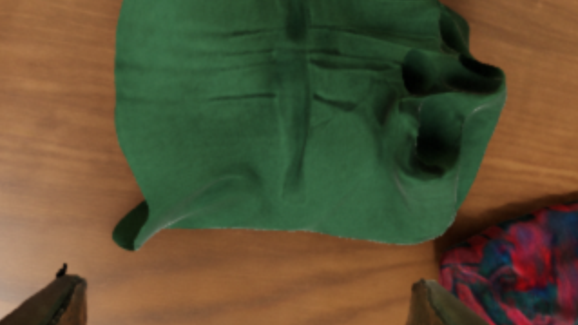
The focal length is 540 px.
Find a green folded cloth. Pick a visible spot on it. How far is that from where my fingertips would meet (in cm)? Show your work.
Where the fingertips would meet: pixel (248, 307), depth ~ 9.7 cm
Green folded cloth: pixel (308, 102), depth ~ 23.9 cm
Ahead = object depth - fingertip depth = 23.9 - 9.7 = 14.2 cm
Right of the fingertips ~ 2.3 cm
Down from the fingertips ~ -3.5 cm
Total distance = sqrt(ahead**2 + right**2 + down**2) = sqrt(14.2**2 + 2.3**2 + (-3.5)**2) = 14.8 cm
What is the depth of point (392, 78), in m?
0.23
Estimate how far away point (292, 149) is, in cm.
24.4
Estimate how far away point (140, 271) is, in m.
0.27
